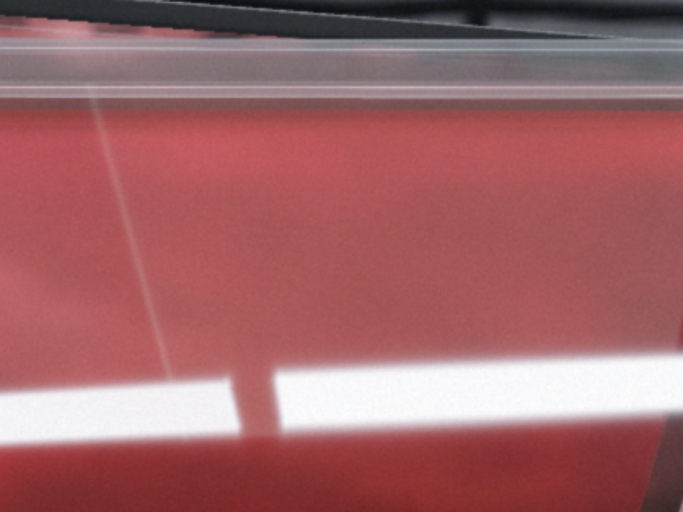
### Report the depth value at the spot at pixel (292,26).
Approximately 8.2 cm.

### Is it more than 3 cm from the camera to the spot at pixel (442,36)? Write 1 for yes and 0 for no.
1

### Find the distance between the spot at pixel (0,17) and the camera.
Approximately 8.1 cm.

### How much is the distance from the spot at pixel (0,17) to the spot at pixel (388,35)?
Approximately 2.6 cm.

